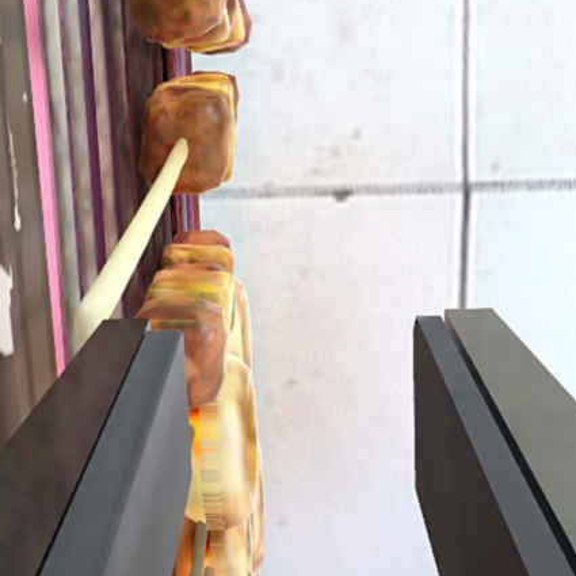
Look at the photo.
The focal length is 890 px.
1. I need to know: is the surface at (241, 423) nearer the camera than the surface at (8, 258) is?
Options: No | Yes
No
2. I need to know: is the surface at (22, 175) nearer the camera than the surface at (183, 372) is?
Options: No | Yes
No
3. I need to know: is the surface at (92, 306) nearer the camera than the surface at (29, 554) is?
Options: Yes | No
No
4. depth from camera for the surface at (466, 358)
Options: 7 centimeters | 13 centimeters
7 centimeters
